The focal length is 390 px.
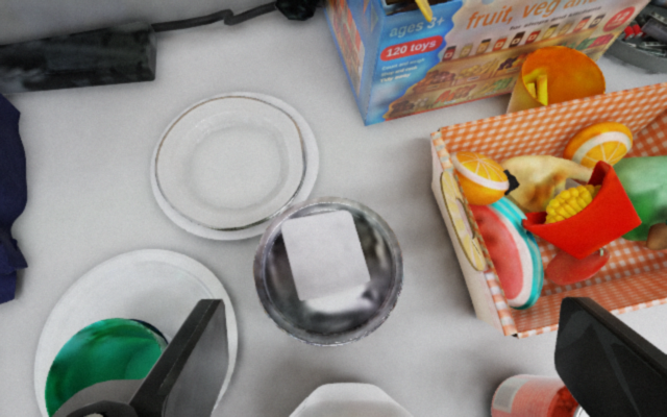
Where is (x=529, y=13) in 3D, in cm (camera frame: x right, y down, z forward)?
(17.2, -17.1, 34.0)

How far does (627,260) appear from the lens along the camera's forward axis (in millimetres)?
389

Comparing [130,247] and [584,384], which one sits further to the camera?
[130,247]

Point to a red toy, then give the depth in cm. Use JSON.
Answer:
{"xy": [572, 230], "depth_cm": 33.6}

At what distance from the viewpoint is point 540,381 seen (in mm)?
293

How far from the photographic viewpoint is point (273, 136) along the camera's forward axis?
434 millimetres

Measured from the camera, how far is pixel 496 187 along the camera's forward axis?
33.0cm

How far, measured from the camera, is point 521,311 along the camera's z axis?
34.0 cm

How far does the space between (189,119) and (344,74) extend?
18.9 cm

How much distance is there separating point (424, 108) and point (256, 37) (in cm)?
23.2

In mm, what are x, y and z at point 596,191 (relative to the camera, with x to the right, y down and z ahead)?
(217, -14, 321)

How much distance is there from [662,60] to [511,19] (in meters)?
0.238

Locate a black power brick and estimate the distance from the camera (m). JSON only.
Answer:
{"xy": [131, 59], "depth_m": 0.443}

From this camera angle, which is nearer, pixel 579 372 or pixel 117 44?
pixel 579 372

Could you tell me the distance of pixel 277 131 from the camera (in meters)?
0.427

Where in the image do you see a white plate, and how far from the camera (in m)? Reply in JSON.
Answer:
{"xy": [217, 164], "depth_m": 0.425}

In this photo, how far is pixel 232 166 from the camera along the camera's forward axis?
0.424m

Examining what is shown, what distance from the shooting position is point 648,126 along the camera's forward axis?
398mm

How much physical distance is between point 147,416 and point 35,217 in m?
0.448

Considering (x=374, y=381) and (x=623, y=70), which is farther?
(x=623, y=70)
